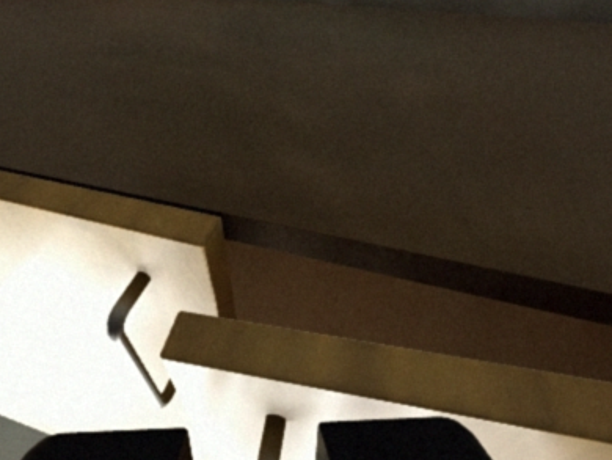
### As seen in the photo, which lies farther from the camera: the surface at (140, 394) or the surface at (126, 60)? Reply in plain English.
Looking at the surface at (140, 394) and the surface at (126, 60), the one further back is the surface at (140, 394).

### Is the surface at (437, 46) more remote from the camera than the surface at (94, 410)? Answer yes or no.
No

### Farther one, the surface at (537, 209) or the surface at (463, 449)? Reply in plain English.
Of the surface at (537, 209) and the surface at (463, 449), the more distant from the viewpoint is the surface at (537, 209).

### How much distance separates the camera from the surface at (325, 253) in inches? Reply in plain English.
Measured from the camera, the surface at (325, 253) is 6.7 in away.

